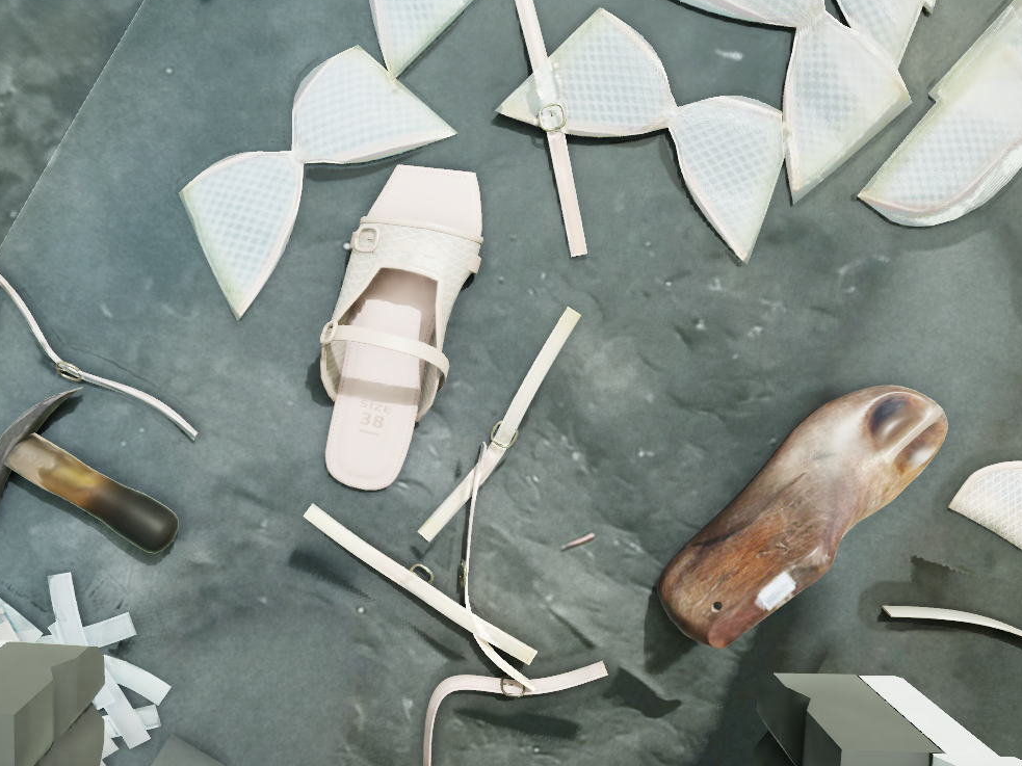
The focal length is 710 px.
1. From the camera, how far is the pink sandal @ (392, 282)?
A: 40 in
B: 21 in
B
2. Judging by the image, how wide do you think the pink sandal @ (392, 282) is, in inches? Roughly is fine.
3 in.
3. Can u tell how long the pink sandal @ (392, 282) is
A: 7 in
B: 10 in
B
